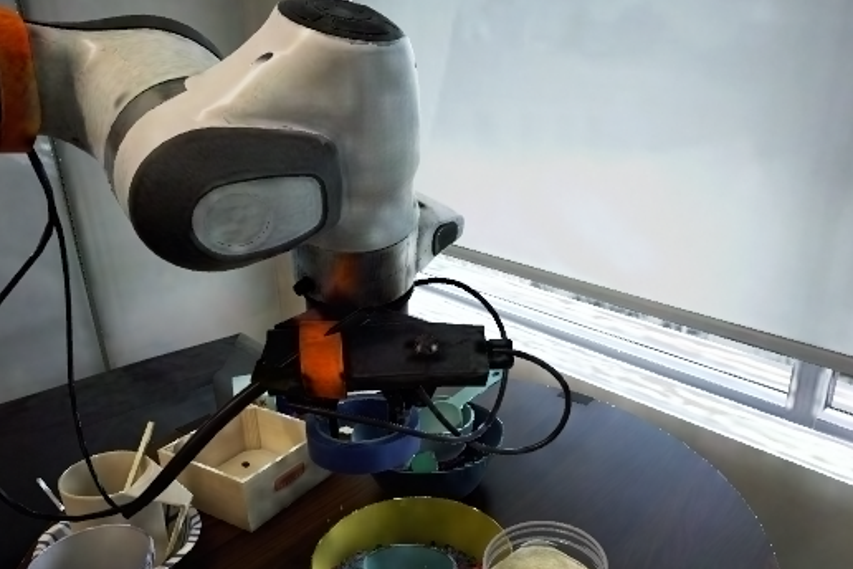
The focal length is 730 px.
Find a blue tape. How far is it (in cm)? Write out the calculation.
Location: (352, 463)
Edge pixels: (307, 439), (407, 461)
Apparent size = √((407 − 307)² + (461 − 439)²) = 102 px
True size ≈ 8.4 cm
Depth = focal length × true size / apparent size = 730 × 8.4 / 102 = 60.1 cm
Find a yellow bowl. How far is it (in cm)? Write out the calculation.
Location: (432, 525)
Edge pixels: (312, 556), (494, 519)
Apparent size = √((494 − 312)² + (556 − 519)²) = 186 px
True size ≈ 16.8 cm
Depth = focal length × true size / apparent size = 730 × 16.8 / 186 = 65.9 cm
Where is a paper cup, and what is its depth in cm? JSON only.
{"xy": [129, 548], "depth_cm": 59.6}
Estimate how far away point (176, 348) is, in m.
2.133
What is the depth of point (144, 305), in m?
2.028
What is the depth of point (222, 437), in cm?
88.1
